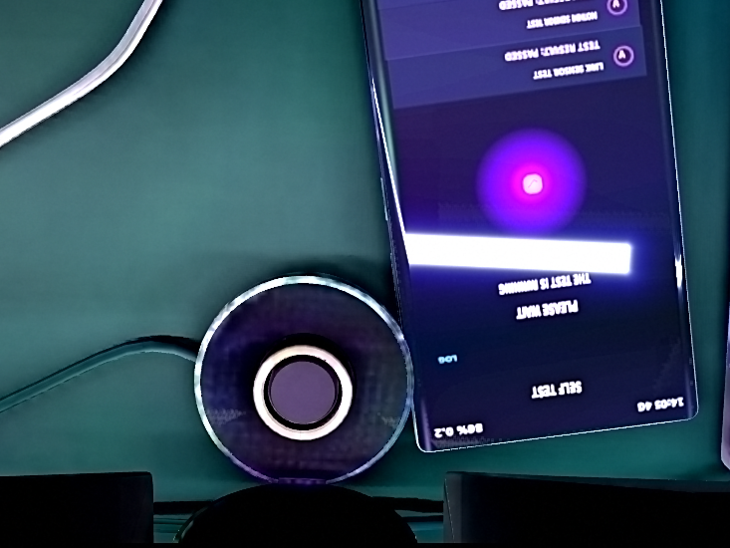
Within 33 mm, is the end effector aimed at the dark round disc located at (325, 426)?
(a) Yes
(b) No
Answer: (a)
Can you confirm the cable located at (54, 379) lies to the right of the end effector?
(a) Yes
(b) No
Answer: (b)
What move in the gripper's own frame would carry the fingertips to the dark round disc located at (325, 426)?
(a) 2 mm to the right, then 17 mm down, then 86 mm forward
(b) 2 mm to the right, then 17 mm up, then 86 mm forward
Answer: (a)
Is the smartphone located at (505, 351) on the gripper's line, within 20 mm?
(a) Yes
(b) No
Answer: (b)
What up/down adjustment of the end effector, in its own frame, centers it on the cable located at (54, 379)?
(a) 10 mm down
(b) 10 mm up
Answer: (a)
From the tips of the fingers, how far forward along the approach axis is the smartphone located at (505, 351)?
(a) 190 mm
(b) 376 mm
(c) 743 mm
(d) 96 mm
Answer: (d)
